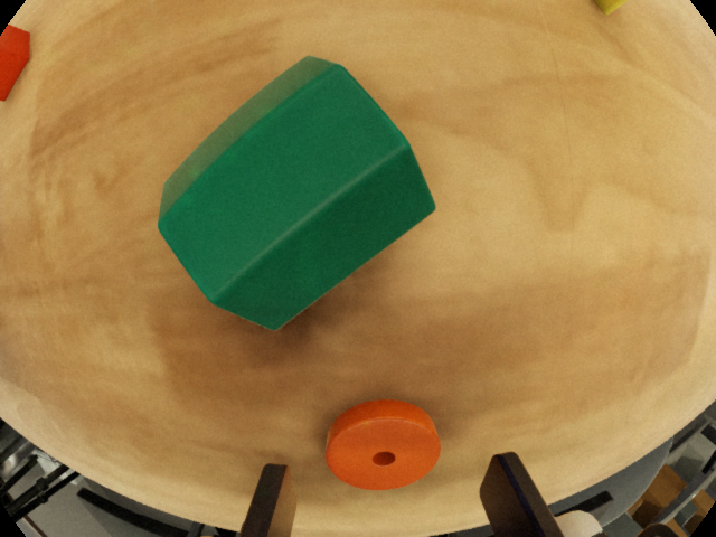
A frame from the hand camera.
For my depth test, please say which of the orange ring near 387,454 and the spot at 147,497 is the farther object.
Answer: the spot at 147,497
In this picture, how far from the camera is the green block near 262,172?
Answer: 1.5 in
Is it the spot at 377,95 or the spot at 405,519 that's farther from the camera?
Answer: the spot at 405,519
Which is the closer of the two, the spot at 477,200 or the spot at 437,498?
Answer: the spot at 477,200
Could you estimate how far the spot at 350,501 is from the camera?
Answer: 3.8 in
Determine whether the spot at 56,275 is located at a distance greater than 1 in from the camera.
Answer: yes
